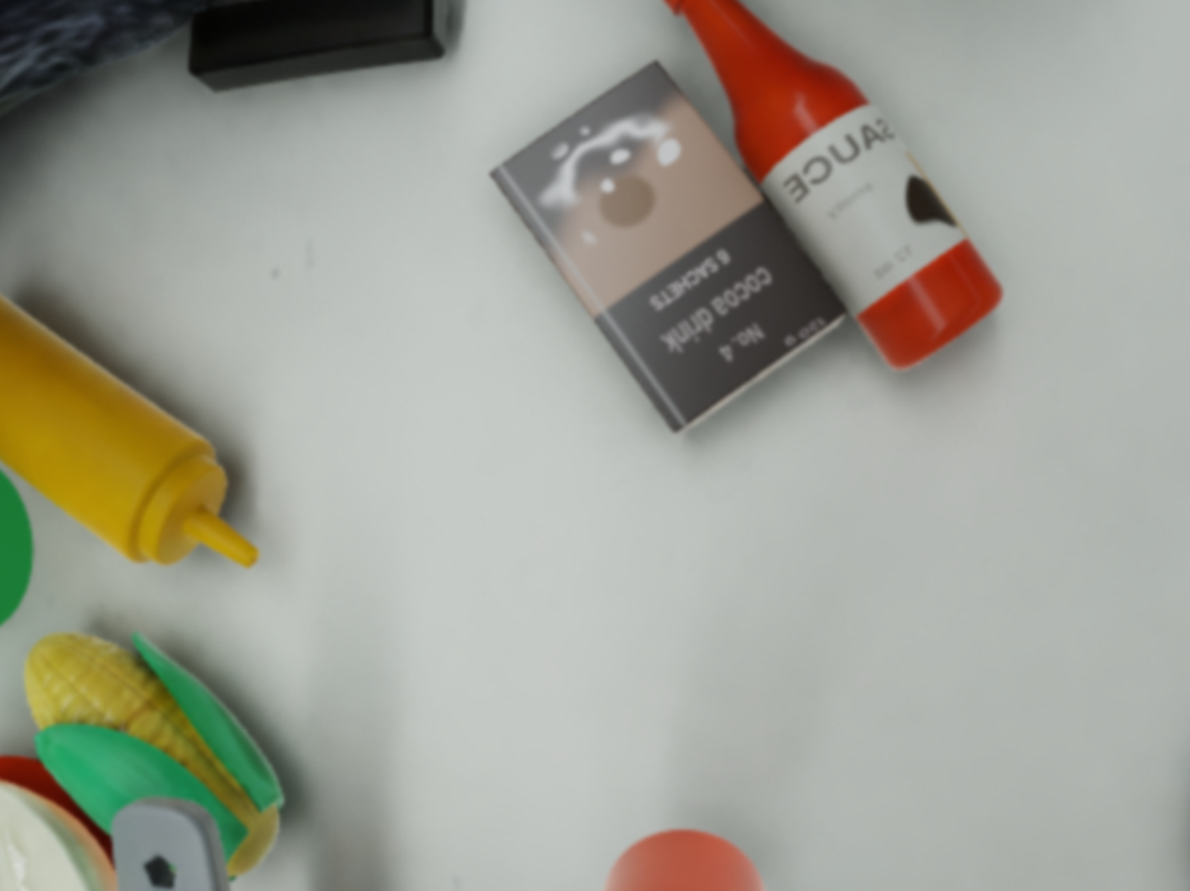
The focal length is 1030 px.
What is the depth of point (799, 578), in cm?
24.9
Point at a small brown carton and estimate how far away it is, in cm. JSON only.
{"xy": [662, 263], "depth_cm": 22.6}
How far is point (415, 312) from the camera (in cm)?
24.6
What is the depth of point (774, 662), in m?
0.249
